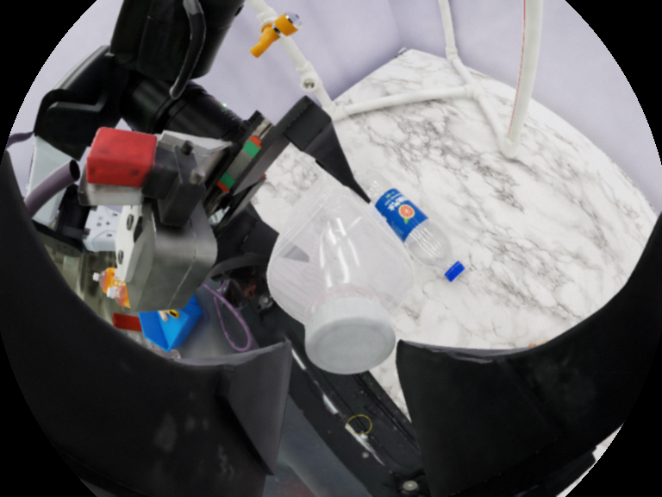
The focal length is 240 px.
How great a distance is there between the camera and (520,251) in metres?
0.297

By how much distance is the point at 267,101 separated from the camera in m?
0.513

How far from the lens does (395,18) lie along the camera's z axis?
46.8cm

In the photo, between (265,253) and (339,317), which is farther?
(265,253)

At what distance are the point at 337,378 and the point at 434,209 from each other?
1.085 feet

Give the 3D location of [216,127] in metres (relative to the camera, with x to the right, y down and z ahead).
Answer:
(-0.068, -0.072, 0.116)

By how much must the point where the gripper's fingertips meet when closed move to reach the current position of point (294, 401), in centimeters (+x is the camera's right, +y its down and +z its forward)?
(-7.3, 23.7, 26.1)

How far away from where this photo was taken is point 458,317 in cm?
31.2

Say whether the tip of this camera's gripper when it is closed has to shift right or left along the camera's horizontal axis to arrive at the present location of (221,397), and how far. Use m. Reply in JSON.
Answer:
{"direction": "left", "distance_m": 0.027}

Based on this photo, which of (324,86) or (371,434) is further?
(324,86)

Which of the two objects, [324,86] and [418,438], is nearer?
[418,438]

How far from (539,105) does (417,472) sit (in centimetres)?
80.3

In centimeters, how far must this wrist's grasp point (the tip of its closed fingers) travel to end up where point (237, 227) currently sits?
13.0

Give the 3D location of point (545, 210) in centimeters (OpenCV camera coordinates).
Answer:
(37.9, -6.6, 29.0)

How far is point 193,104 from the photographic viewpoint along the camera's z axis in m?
0.110

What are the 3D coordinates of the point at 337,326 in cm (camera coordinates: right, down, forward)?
(0.2, 3.0, 8.7)

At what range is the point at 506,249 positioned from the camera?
12.12 inches

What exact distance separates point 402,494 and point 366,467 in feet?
0.275

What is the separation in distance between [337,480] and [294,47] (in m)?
0.819

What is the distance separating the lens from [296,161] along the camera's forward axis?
0.540 metres

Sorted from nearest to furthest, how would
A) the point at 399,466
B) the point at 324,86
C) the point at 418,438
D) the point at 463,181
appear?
the point at 418,438
the point at 399,466
the point at 463,181
the point at 324,86

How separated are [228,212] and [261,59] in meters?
0.503

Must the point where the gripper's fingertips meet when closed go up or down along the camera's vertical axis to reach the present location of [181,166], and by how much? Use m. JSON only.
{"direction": "up", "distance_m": 0.065}

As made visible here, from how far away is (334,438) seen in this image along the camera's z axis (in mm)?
313

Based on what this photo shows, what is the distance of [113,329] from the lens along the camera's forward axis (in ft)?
0.054

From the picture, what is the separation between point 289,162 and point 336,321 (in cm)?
53.2

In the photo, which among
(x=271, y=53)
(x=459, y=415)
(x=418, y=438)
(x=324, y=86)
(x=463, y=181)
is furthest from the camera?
(x=324, y=86)
